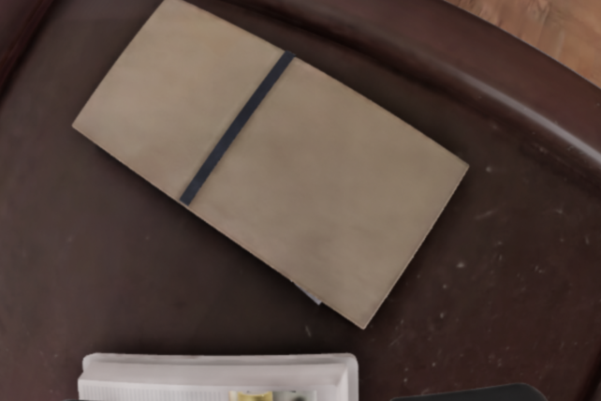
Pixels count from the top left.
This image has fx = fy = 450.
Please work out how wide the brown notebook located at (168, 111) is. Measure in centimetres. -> 8
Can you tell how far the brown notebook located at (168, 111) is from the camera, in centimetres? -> 19
